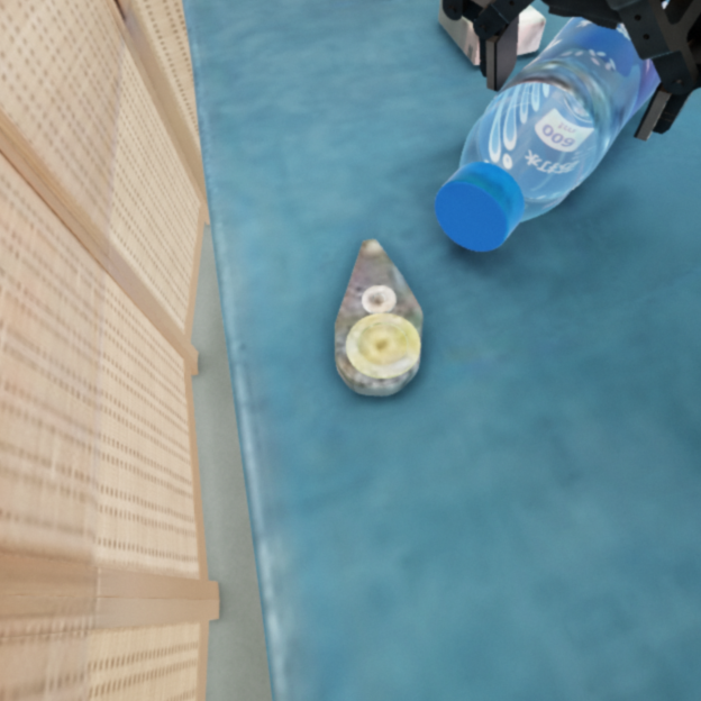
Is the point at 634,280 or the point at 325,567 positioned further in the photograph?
the point at 634,280

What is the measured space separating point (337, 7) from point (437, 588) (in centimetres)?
47.3

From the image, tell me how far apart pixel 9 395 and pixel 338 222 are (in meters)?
0.379

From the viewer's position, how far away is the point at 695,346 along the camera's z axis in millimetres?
210

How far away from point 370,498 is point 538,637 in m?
0.079

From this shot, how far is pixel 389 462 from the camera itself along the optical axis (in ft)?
0.636

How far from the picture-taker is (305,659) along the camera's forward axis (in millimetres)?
160

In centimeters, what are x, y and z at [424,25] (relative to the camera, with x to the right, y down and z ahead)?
(6.3, -27.9, 37.5)

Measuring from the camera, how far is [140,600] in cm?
54.6

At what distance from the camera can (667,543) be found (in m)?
0.170

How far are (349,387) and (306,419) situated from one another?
1.02 inches

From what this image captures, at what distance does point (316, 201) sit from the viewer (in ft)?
0.915

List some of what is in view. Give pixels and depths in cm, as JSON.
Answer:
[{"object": "blue bottle", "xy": [472, 193], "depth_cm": 20.2}]

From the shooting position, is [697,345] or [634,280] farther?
[634,280]

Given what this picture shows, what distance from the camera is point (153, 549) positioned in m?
0.614

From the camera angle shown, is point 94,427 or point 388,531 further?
point 94,427

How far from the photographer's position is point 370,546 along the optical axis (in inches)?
6.98

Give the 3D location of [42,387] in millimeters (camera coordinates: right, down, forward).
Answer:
(-336, 40, 472)
